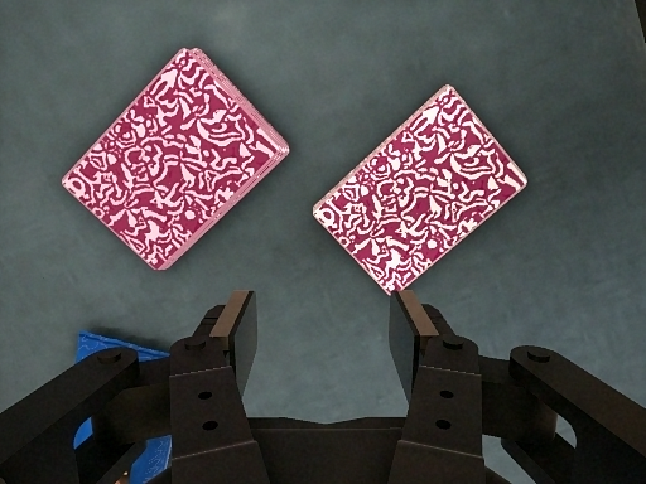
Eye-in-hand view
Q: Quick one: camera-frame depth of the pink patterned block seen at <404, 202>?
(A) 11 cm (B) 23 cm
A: B
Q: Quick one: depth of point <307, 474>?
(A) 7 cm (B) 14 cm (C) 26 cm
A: A
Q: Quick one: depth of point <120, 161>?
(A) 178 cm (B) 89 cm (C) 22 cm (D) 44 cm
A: C
